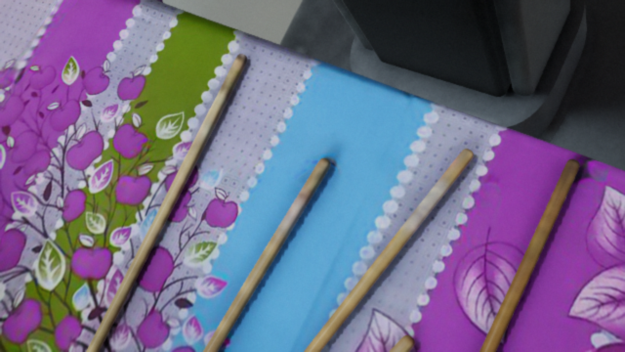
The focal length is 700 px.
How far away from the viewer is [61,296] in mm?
400

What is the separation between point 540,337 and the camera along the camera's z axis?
0.318 m

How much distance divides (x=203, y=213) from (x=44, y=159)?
0.121 m

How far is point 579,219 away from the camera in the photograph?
1.088 ft

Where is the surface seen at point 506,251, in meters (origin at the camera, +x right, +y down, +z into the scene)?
(0.093, 0.036, 0.336)

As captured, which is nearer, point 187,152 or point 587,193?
point 587,193

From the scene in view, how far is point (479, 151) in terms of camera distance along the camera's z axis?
14.07 inches

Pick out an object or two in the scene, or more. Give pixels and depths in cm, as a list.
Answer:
- tan wooden chopstick [451,175]: 34.9 cm
- brown wooden chopstick [513,298]: 32.0 cm

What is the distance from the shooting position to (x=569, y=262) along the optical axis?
12.84 inches

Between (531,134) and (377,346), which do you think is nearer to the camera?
(377,346)

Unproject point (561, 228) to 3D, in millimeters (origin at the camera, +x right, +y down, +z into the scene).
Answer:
(118, 25, 333)

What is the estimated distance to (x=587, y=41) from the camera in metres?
0.820

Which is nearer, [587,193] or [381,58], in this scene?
[587,193]

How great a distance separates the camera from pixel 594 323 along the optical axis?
0.314 m

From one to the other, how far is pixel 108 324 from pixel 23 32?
0.741 feet

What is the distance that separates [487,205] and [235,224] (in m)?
0.135

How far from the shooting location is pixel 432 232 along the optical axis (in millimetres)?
351

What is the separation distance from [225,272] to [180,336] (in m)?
0.041
